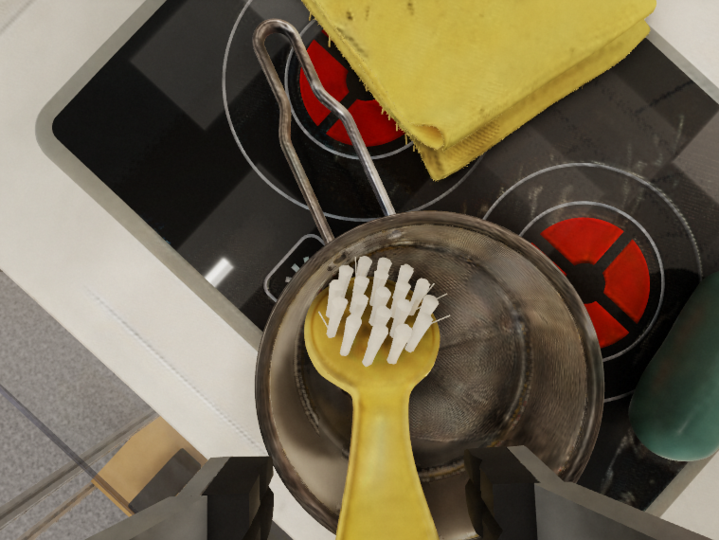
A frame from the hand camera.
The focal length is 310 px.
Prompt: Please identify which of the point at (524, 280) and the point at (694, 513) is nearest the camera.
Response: It's the point at (524, 280).

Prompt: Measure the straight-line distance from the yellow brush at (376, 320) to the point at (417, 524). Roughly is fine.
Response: They're about 2 in apart.

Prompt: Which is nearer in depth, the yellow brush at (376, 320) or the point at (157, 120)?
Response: The yellow brush at (376, 320) is closer.

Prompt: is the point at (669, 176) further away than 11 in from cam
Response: no

